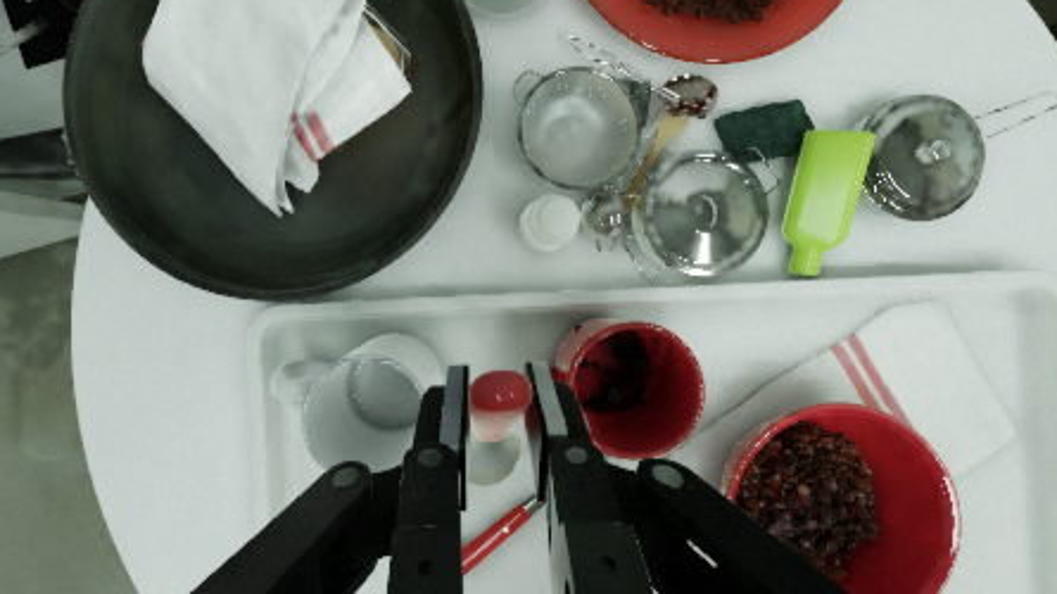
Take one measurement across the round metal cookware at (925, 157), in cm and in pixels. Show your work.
Real size ≈ 9.3 cm
Opposite edges: (925, 95), (925, 213)
Apparent size = 213 − 95 = 118 px
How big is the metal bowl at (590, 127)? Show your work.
Real size ≈ 9.5 cm
Opposite edges: (574, 66), (586, 189)
Apparent size = √((586 − 574)² + (189 − 66)²) = 124 px
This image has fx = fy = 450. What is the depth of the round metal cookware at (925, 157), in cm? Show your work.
Depth = focal length × real size / apparent size = 450 × 9.3 / 118 = 35.5 cm
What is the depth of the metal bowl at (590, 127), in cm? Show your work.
Depth = focal length × real size / apparent size = 450 × 9.5 / 124 = 34.5 cm
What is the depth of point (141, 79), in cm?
37.8
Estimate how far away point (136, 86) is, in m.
0.38
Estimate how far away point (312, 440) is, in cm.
28.7
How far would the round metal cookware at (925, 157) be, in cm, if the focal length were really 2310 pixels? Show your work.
Depth = focal length × real size / apparent size = 2310 × 9.3 / 118 = 182.1 cm
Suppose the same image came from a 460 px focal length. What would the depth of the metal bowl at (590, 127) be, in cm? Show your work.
Depth = focal length × real size / apparent size = 460 × 9.5 / 124 = 35.2 cm
